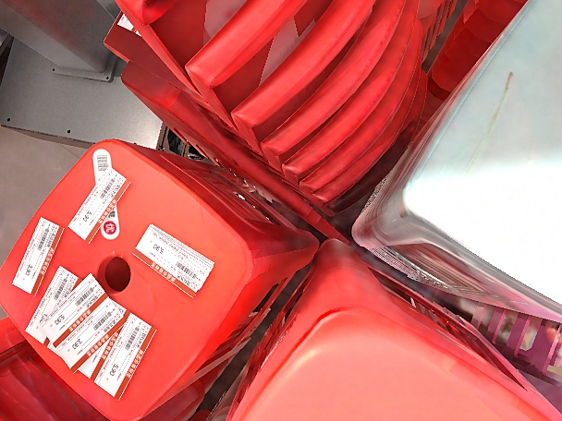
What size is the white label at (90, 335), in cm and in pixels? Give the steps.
True size ≈ 9.2 cm
Edge pixels: (64, 361), (117, 309)
Size in pixels = sqrt((117 - 64)^2 + (361 - 309)^2) = 74 px
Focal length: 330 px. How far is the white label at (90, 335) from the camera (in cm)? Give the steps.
Depth = focal length * true size / size in pixels = 330 * 9.2 / 74 = 41.0 cm
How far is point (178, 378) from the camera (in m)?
0.38
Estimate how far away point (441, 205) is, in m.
0.35
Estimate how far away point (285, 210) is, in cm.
117.6
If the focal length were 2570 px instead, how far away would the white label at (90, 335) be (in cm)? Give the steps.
Depth = focal length * true size / size in pixels = 2570 * 9.2 / 74 = 319.5 cm
